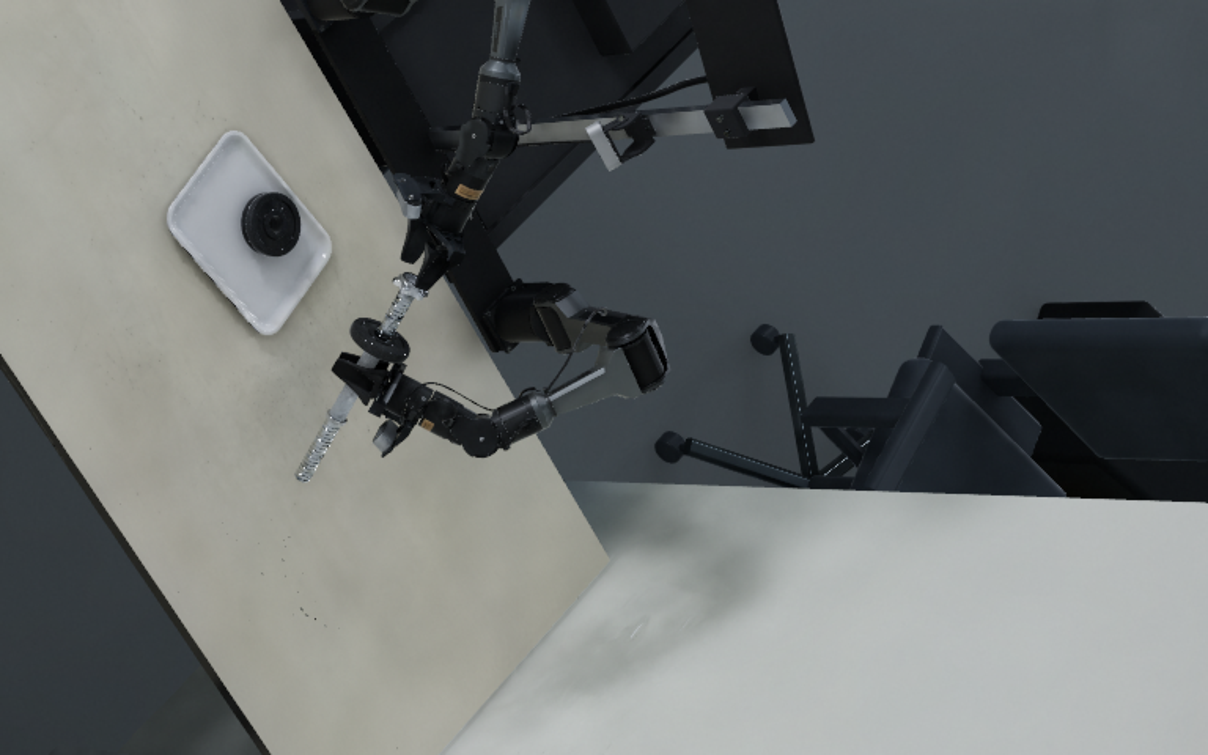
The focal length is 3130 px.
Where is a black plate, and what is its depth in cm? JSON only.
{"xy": [367, 326], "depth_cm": 446.9}
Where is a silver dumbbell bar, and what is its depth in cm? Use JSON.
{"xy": [348, 394], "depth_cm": 448.9}
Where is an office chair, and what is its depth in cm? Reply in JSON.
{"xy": [931, 455], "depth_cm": 617.3}
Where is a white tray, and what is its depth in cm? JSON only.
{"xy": [209, 202], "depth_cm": 451.2}
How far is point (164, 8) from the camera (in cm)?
446.0
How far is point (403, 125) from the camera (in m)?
4.73
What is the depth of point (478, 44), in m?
4.87
